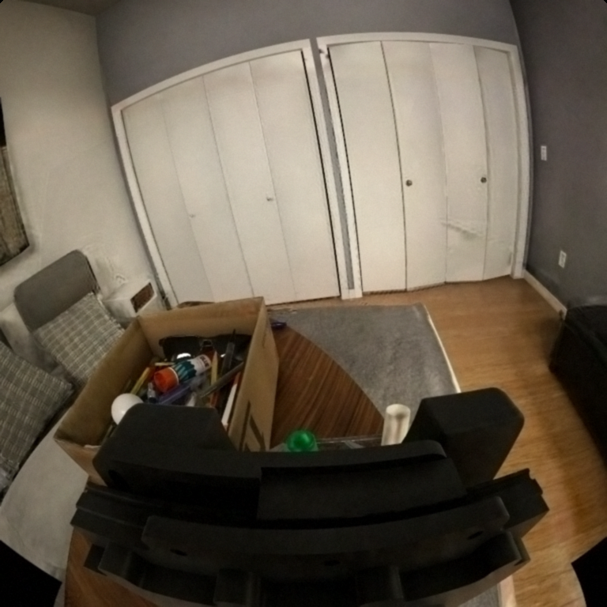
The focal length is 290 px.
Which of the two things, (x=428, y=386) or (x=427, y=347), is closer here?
(x=428, y=386)

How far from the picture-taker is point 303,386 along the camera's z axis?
0.373m

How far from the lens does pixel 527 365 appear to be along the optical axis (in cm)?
140.3

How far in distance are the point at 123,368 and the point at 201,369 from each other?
112mm

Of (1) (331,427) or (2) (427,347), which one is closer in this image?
(1) (331,427)

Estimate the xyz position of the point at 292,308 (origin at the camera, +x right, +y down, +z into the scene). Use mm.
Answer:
(-61, 27, 1566)

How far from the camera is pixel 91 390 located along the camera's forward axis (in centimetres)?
26.9

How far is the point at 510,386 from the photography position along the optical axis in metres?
1.320

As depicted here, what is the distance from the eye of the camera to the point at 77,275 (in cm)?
145.8

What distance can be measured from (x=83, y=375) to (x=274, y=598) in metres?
1.579

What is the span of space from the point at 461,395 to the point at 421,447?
0.018 m

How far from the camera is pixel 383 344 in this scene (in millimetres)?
1168

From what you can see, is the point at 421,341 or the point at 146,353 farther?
the point at 421,341

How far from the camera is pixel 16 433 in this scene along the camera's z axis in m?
0.651

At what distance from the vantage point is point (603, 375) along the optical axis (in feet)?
2.707

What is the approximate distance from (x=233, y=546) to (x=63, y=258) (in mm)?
2007

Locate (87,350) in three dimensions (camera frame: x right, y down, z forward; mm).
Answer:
(-1095, 238, 1198)
